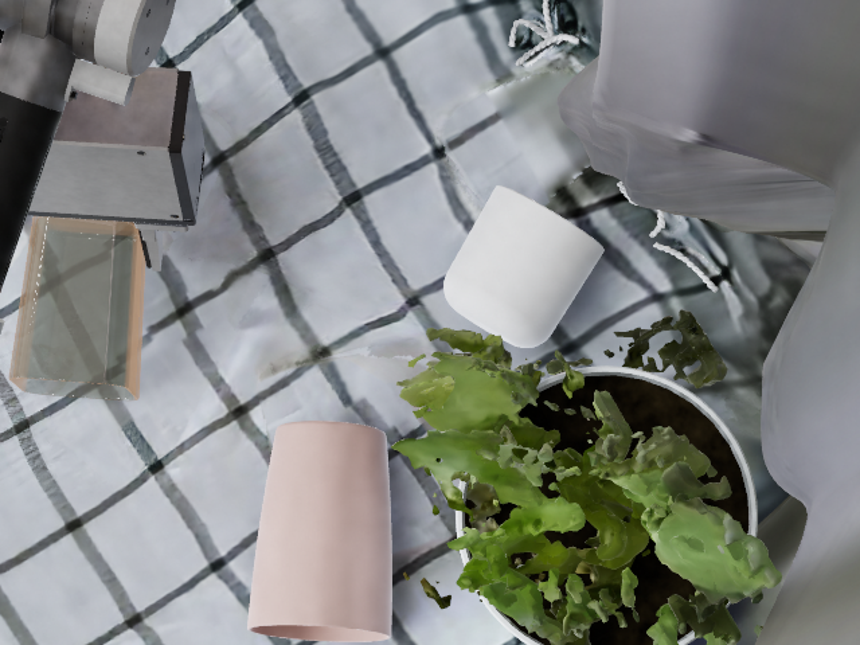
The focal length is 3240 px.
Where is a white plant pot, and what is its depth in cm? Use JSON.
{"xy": [622, 520], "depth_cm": 154.1}
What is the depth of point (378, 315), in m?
1.746
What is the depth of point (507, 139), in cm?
175.1
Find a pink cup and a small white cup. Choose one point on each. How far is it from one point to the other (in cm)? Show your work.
Pink cup: at (313, 523), depth ≈ 166.5 cm
Small white cup: at (496, 278), depth ≈ 168.0 cm
Gap in the image plane ≈ 15.7 cm
Depth gap = 168.0 − 166.5 = 1.5 cm
Distance = √(gap in the image plane² + depth gap²) = √(15.7² + 1.5²) = 15.8 cm
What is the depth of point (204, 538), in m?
1.737
